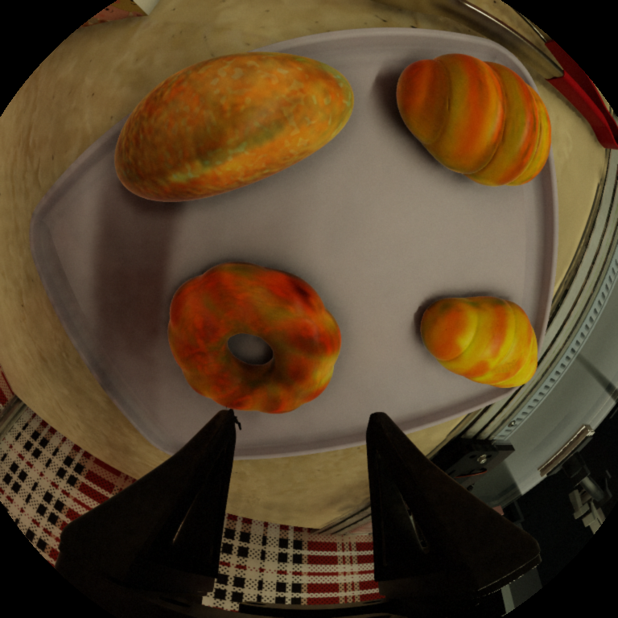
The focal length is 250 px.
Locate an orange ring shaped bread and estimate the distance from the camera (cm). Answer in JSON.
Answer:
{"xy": [259, 310], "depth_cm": 11.9}

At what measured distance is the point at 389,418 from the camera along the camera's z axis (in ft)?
0.282

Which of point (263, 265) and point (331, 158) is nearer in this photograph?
point (331, 158)

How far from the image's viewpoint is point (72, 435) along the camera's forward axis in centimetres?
26.0

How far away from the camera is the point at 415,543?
0.189 ft

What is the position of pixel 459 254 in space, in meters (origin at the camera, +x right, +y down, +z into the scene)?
(0.088, -0.032, 0.126)

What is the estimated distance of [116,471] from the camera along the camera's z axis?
0.327 m

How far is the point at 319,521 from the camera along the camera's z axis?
33.0cm

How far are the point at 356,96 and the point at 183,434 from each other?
29.4 centimetres

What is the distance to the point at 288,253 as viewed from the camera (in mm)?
128

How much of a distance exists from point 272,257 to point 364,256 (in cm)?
4.8

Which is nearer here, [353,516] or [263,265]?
[263,265]

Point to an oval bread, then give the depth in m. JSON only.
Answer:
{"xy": [175, 159], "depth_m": 0.069}

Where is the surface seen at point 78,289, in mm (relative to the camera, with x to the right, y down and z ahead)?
(-179, -15, 136)

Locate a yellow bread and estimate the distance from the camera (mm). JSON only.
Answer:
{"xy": [491, 324], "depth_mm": 117}

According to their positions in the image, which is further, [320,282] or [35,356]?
[35,356]

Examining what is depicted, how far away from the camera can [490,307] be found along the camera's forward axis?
12.1cm

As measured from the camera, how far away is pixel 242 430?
0.195m

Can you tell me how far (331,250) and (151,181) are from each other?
92 mm

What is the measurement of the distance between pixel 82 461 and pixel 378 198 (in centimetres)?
65.2
